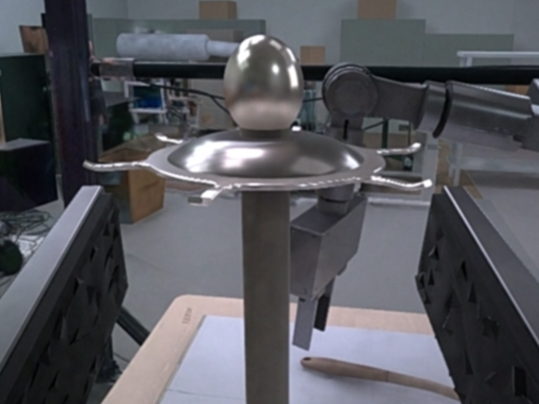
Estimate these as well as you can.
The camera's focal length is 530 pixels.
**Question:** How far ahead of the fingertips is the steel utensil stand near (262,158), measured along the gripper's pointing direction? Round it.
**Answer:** 3in

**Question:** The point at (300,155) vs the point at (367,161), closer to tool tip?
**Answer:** The point at (300,155)

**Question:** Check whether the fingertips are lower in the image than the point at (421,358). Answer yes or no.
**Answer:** No

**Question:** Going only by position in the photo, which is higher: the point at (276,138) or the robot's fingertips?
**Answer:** The point at (276,138)

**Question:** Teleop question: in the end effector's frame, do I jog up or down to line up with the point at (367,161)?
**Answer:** Down

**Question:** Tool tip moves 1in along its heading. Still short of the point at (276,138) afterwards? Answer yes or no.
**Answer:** Yes

